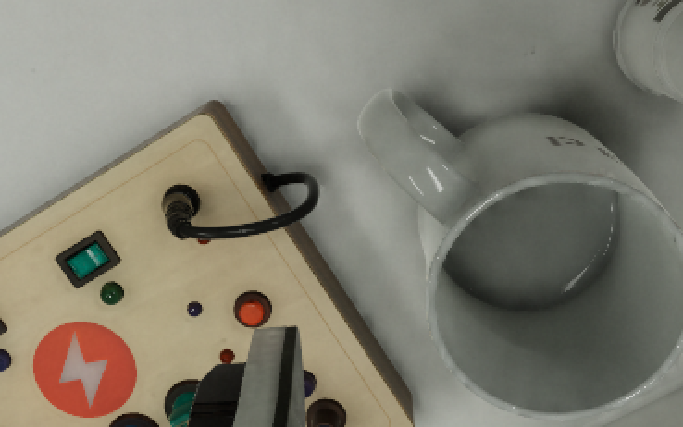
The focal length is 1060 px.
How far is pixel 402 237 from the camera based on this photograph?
0.42 metres

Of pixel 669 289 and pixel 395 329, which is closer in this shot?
pixel 669 289

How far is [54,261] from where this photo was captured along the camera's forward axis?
0.39 metres

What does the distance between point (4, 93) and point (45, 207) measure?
51 mm

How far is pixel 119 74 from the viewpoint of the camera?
404mm

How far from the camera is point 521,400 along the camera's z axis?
337 millimetres

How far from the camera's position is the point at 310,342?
400mm

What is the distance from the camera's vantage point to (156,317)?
39.9cm

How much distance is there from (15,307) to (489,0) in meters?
0.21

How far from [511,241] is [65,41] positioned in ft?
0.62

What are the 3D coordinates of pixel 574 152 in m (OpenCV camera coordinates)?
(0.074, -0.019, 0.336)

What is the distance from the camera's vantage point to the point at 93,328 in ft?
1.32

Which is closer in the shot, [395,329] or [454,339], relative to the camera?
[454,339]

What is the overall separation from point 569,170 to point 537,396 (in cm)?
7.8

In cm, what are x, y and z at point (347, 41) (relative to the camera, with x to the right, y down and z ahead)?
(0.2, -6.5, 39.7)

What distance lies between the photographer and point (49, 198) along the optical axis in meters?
0.42

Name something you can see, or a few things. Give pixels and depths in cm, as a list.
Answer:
- white printed mug (535,239): 40.9 cm
- white small bottle (676,43): 33.4 cm
